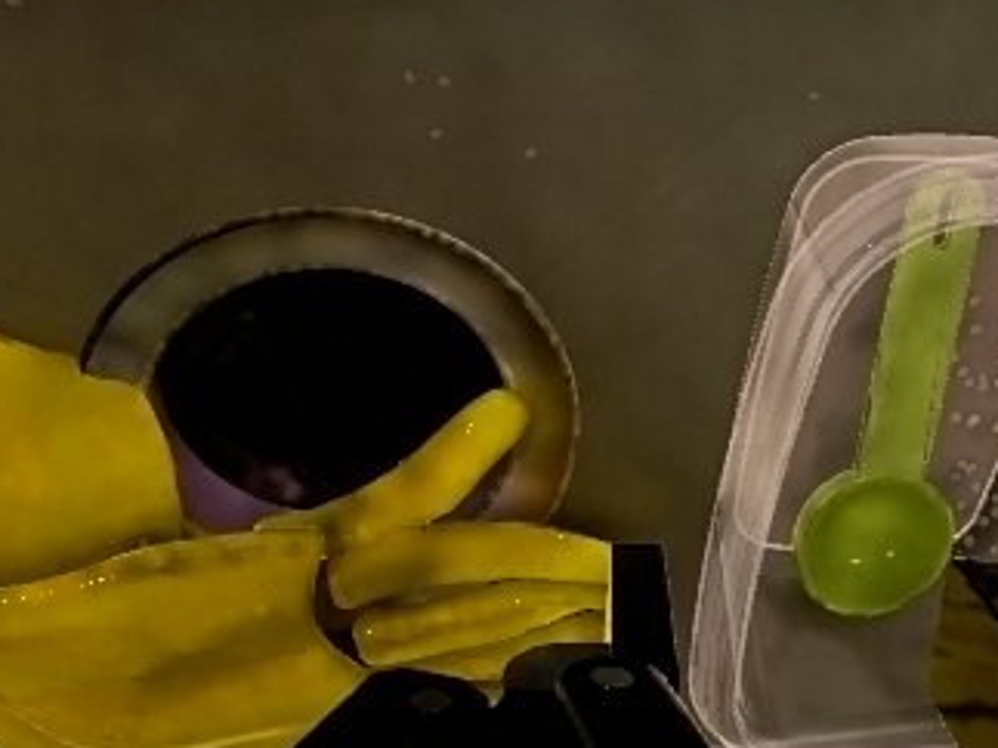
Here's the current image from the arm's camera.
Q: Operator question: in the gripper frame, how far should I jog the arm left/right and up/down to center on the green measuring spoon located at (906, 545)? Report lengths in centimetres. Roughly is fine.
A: Move the gripper 6 cm to the right and 5 cm down.
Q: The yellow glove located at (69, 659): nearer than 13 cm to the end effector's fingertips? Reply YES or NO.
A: NO
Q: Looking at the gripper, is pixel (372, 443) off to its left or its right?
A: Looks like left.
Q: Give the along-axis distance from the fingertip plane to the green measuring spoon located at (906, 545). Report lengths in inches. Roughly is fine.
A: 6 in more.
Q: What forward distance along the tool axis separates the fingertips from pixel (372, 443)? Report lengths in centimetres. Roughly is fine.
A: Approx. 19 cm.
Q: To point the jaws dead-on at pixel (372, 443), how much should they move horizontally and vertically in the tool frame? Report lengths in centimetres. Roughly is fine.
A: The alignment correction needed for pixel (372, 443) in gripper coordinates is 9 cm to the left and 4 cm down.
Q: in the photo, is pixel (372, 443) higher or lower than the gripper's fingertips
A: In the photo, pixel (372, 443) appears higher than the gripper's fingertips.
